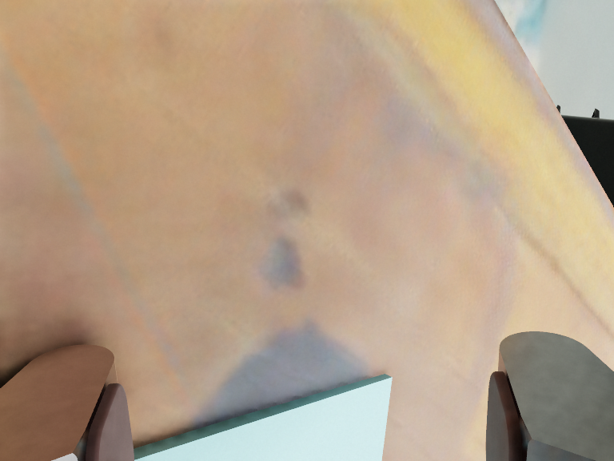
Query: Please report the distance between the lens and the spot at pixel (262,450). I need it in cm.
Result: Depth: 22.0 centimetres.
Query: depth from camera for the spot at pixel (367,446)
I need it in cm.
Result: The depth is 25.9 centimetres.
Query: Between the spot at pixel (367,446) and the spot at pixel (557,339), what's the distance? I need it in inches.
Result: Roughly 4.6 inches in a straight line.
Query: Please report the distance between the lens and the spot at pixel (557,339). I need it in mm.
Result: The camera is 165 millimetres from the spot at pixel (557,339).
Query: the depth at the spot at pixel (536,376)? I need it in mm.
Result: Approximately 149 millimetres.
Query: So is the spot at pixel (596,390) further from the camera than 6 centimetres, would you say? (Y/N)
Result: Y.
